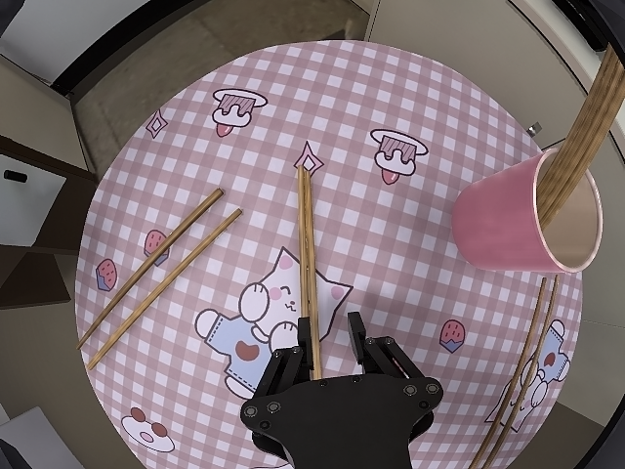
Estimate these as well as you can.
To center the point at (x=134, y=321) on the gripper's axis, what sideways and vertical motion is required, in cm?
17.6 to the left and 4.3 down
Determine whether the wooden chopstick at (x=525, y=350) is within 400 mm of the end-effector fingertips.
Yes
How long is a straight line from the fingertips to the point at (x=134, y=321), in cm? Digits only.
18.8
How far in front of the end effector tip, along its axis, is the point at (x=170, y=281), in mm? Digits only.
62
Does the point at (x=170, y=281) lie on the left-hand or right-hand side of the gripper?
left
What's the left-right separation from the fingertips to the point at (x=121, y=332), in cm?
19.1 to the left
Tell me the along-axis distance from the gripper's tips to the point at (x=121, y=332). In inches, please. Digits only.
1.5
